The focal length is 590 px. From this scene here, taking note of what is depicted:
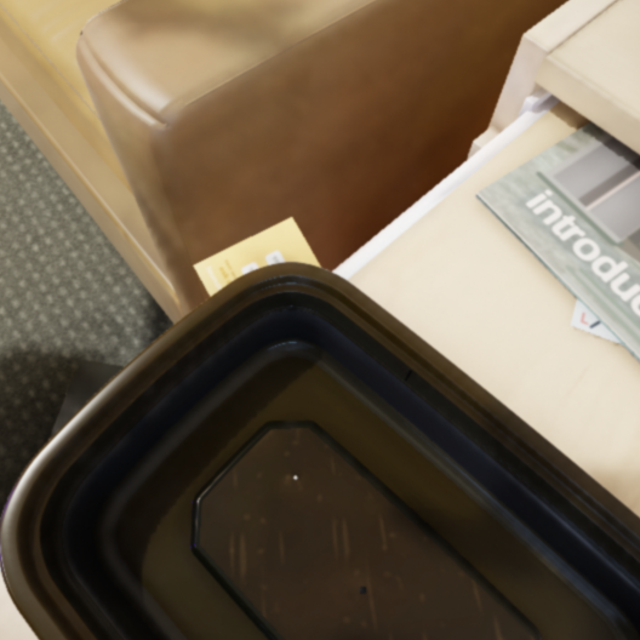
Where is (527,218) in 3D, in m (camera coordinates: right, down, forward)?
(0.105, -0.051, 0.293)

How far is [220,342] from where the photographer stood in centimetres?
23.4

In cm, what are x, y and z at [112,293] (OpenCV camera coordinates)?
(-36.4, -4.7, 105.0)

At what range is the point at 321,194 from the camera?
0.509m

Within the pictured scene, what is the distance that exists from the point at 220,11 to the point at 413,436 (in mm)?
277

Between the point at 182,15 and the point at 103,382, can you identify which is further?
the point at 103,382

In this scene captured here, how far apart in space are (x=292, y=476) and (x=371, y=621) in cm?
5.8

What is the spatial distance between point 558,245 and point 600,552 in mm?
142

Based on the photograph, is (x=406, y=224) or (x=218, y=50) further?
(x=218, y=50)

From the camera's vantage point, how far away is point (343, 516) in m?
0.233

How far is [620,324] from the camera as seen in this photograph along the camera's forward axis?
0.270 meters

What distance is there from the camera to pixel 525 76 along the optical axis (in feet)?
1.039

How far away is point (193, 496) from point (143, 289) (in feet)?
2.845

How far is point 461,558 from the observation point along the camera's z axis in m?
0.229

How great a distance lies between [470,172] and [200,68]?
0.541 feet

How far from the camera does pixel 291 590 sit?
0.223 metres

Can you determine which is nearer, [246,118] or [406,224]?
[406,224]

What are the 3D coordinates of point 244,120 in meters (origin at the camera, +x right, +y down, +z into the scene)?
(-0.048, -0.126, 0.367)

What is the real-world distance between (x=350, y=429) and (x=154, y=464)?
8.0 cm

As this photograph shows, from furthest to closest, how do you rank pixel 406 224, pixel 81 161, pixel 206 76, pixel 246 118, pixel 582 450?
pixel 81 161
pixel 246 118
pixel 206 76
pixel 406 224
pixel 582 450

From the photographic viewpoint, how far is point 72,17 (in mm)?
726

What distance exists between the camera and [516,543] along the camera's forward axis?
23.3cm

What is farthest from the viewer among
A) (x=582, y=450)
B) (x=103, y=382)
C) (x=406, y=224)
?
(x=103, y=382)
